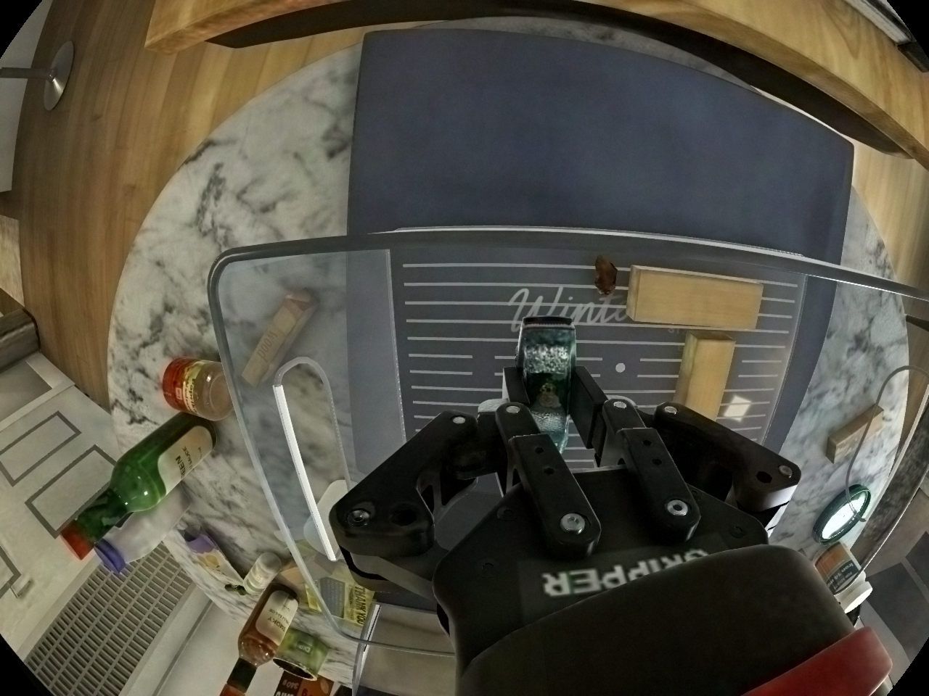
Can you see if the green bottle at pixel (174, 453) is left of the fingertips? yes
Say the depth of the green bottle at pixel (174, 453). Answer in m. 0.234
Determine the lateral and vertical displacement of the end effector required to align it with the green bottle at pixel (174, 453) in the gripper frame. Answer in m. 0.271 left / 0.086 down
